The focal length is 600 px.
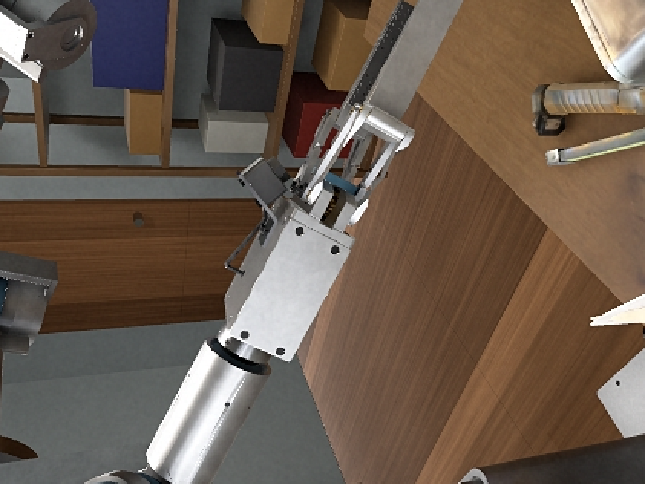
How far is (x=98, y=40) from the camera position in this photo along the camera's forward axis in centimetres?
195.5

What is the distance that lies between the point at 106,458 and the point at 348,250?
11.61 inches

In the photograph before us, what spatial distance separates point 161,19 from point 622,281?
5.893ft

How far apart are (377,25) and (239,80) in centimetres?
127.9

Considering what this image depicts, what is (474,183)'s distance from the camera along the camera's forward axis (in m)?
2.034

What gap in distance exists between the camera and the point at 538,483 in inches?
23.15

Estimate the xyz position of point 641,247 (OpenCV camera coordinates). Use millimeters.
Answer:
(287, 5, 542)

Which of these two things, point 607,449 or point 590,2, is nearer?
point 590,2

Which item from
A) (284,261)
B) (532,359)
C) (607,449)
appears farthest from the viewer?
(532,359)

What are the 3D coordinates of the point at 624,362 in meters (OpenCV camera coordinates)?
(0.745, 0.297, 1.479)

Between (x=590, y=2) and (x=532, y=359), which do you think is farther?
(x=532, y=359)

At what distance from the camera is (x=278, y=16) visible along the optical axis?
6.818 feet

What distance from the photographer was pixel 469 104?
775mm

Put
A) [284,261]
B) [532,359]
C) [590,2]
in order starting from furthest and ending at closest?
[532,359], [284,261], [590,2]

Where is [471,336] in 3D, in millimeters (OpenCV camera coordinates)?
(515, 327, 2075)

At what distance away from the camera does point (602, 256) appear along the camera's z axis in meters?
0.582

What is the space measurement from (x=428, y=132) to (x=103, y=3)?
3.960ft

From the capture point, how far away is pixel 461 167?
2.097m

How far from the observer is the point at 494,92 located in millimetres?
729

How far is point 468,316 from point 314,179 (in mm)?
1839

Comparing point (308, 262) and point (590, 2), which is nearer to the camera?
point (590, 2)

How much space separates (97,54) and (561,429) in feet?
6.051

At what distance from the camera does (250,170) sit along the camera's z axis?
35.0cm
